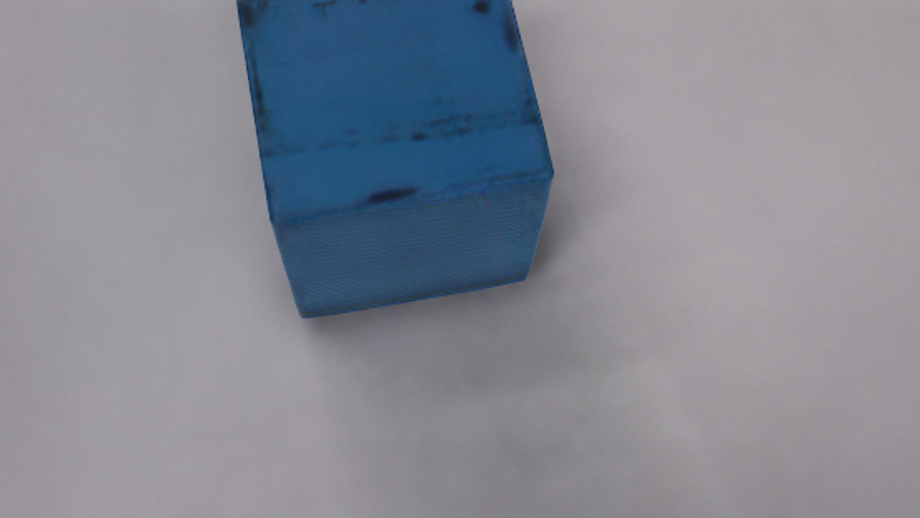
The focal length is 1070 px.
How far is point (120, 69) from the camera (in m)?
0.251
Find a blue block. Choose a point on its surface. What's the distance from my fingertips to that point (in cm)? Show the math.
Where the fingertips would meet: at (463, 489), depth: about 9.3 cm
Blue block: at (373, 97), depth: about 19.1 cm
Ahead = object depth - fingertip depth = 19.1 - 9.3 = 9.8 cm
Right of the fingertips: about -1.1 cm
Down from the fingertips: about -5.5 cm
Straight-line distance = sqrt(ahead^2 + right^2 + down^2) = sqrt(9.8^2 + (-1.1)^2 + (-5.5)^2) = 11.3 cm
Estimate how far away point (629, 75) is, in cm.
25.0
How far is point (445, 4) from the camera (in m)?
0.197
